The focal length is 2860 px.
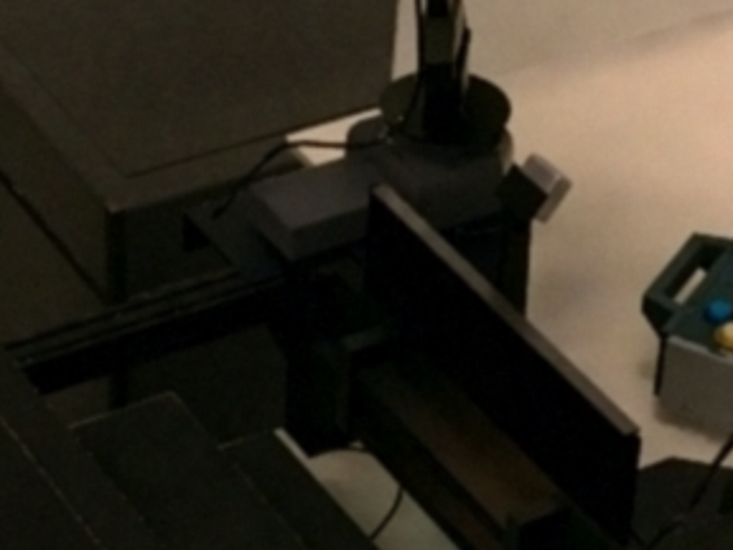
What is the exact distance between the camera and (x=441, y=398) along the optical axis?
249.8 cm

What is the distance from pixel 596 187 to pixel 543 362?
1.974 ft

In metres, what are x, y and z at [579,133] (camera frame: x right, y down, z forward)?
(0.222, -0.147, 2.990)

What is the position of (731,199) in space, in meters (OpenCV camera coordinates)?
(0.370, -0.076, 2.902)

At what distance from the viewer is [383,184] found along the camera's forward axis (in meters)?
2.630

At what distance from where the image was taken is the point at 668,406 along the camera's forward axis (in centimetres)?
259.9

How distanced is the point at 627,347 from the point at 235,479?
45.1 cm

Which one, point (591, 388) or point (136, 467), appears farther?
point (136, 467)

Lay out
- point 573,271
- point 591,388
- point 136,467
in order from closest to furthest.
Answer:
1. point 591,388
2. point 136,467
3. point 573,271

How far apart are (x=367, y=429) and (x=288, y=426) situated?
0.652 ft

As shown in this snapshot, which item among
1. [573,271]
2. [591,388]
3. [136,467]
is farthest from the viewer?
[573,271]

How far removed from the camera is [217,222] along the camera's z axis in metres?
2.643

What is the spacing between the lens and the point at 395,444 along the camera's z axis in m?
2.525

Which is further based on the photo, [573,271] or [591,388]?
[573,271]

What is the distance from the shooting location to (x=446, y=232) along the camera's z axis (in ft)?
8.648

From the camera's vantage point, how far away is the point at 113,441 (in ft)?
8.126

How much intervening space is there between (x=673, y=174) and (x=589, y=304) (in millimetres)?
249

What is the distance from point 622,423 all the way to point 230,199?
50.5 centimetres

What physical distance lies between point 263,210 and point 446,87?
0.659 ft

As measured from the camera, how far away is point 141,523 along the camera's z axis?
90.26 inches

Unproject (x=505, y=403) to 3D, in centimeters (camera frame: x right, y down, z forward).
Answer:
(11.7, 10.8, 241.4)

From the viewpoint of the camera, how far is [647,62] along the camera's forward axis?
3.109 metres
